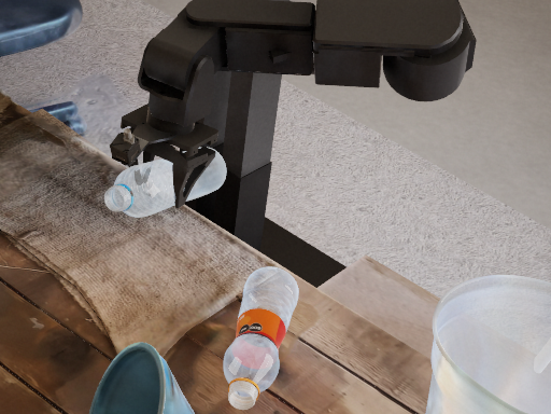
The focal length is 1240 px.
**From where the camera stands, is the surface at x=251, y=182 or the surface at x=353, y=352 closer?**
The surface at x=353, y=352

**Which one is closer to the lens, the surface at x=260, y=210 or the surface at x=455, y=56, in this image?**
The surface at x=455, y=56

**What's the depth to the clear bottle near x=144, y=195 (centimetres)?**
Approx. 144 centimetres

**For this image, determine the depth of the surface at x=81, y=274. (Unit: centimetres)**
Approx. 152 centimetres

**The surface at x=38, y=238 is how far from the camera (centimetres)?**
Approx. 157 centimetres

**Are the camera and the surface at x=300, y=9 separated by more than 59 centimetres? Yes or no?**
Yes

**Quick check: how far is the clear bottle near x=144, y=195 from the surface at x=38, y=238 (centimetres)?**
Approx. 20 centimetres

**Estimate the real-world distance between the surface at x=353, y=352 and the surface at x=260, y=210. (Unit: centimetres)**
Approx. 74 centimetres

